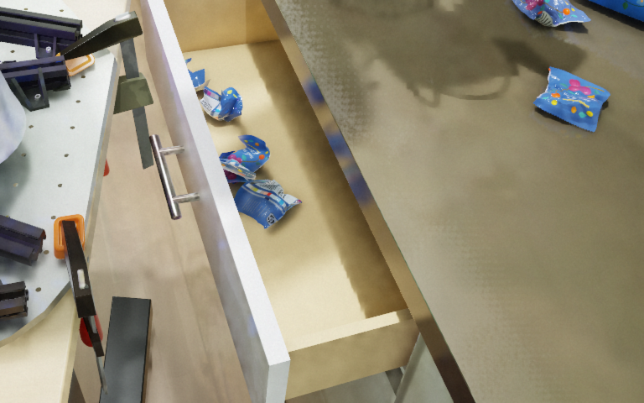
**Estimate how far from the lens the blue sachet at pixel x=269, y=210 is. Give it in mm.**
864 mm

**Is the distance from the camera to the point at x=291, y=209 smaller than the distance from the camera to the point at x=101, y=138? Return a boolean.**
false

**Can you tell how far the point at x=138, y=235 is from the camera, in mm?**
1773 mm

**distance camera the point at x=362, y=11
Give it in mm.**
870 mm

